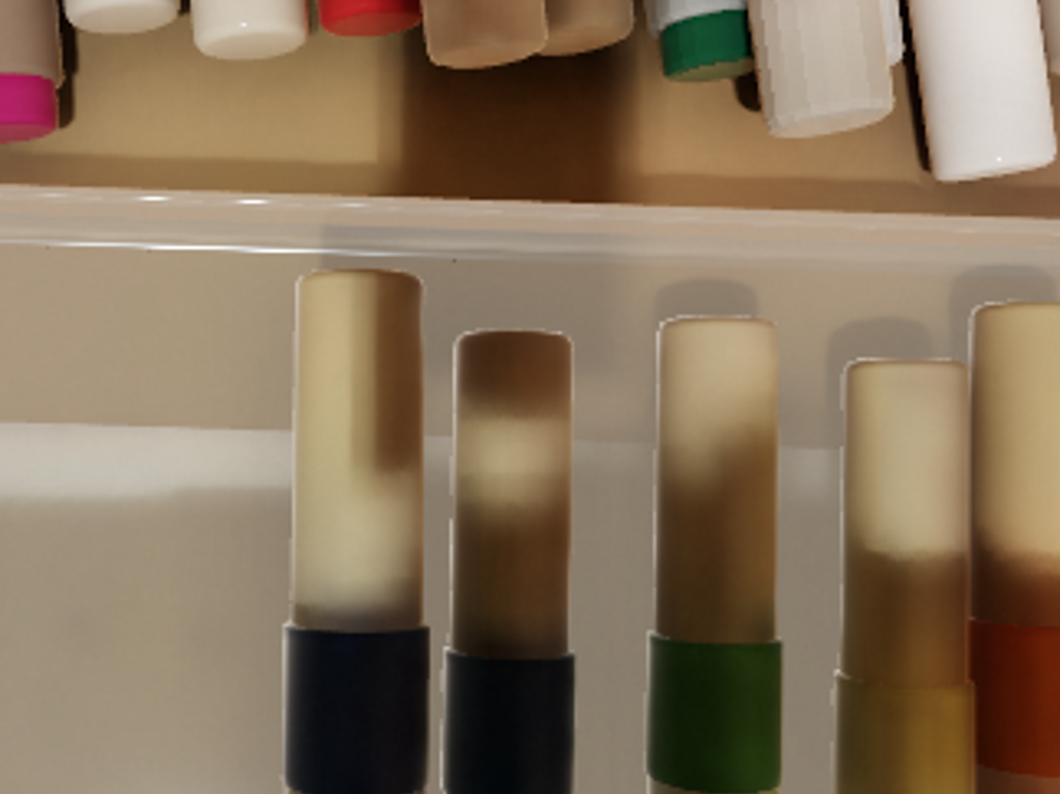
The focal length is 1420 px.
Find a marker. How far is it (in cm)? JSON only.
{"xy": [326, 752], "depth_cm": 10.1}
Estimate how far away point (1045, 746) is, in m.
0.11
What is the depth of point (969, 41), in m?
0.12
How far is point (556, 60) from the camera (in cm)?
12.6
